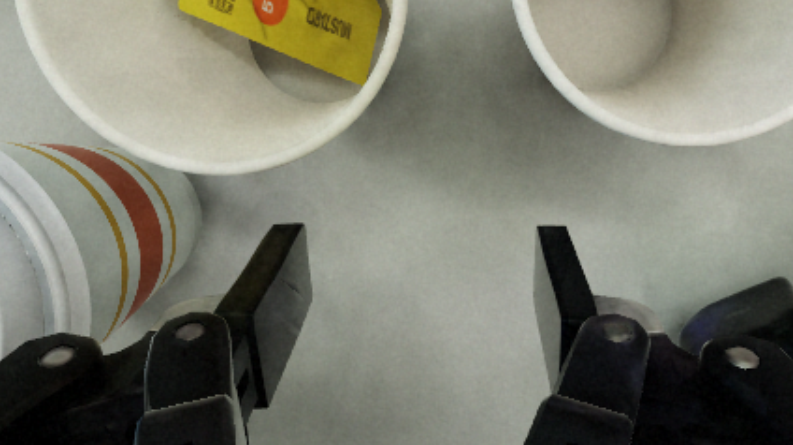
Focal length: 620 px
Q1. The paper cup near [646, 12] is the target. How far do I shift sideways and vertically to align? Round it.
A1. Right: 0.08 metres, then up: 0.04 metres.

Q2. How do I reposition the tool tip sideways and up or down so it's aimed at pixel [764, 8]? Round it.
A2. Right: 0.10 metres, then up: 0.05 metres.

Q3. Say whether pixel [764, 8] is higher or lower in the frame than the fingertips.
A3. Higher.

